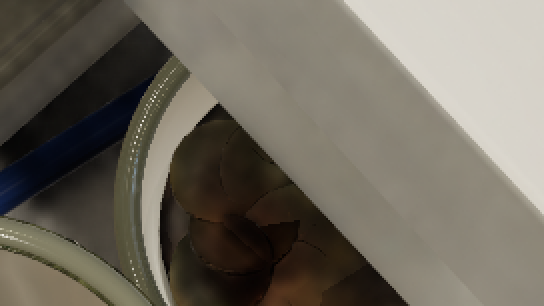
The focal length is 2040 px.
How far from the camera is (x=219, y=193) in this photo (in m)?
0.352

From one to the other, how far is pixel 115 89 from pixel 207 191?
5.1cm

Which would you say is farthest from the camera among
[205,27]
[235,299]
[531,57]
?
[235,299]

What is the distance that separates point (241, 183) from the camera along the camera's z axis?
35.2 centimetres

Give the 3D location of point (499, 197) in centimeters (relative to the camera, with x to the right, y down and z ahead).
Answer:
(1.6, 0.3, 14.4)

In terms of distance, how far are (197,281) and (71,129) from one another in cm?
5.2

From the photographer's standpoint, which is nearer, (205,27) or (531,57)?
(531,57)

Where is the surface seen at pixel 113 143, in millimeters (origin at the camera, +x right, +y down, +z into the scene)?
(-30, -2, 388)

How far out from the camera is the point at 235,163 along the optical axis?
0.352 metres

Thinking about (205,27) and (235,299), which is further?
(235,299)

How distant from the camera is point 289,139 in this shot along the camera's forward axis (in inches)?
10.86

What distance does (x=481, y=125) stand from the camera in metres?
0.140

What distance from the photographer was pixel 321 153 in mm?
266

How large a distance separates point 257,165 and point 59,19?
0.043 m

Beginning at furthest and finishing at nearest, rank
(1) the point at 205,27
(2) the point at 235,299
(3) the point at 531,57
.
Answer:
(2) the point at 235,299 > (1) the point at 205,27 > (3) the point at 531,57

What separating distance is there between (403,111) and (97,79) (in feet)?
0.824

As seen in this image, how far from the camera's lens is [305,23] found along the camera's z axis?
153 mm

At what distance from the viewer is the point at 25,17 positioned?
0.357 meters

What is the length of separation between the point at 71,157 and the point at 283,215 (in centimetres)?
5.4

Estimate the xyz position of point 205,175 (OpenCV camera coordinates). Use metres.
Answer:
(-0.012, 0.004, 0.353)

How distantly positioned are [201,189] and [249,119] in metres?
0.066

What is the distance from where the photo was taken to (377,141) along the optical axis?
16.1cm
